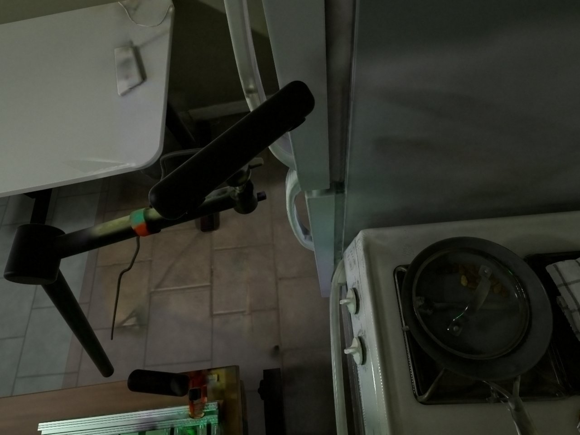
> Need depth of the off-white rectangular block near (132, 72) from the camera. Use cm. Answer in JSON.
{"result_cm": 113.4}
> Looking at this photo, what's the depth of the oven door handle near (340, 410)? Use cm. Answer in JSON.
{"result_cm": 64.4}
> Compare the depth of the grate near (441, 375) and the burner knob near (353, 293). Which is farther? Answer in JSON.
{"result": "burner knob"}
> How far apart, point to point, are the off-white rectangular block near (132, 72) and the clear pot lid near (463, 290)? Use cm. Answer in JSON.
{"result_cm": 116.9}
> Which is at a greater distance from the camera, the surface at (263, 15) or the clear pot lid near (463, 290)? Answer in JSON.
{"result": "surface at (263, 15)"}
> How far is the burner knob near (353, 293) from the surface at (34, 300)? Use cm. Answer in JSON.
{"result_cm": 174.8}
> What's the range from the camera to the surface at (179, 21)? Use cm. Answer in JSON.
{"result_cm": 145.4}
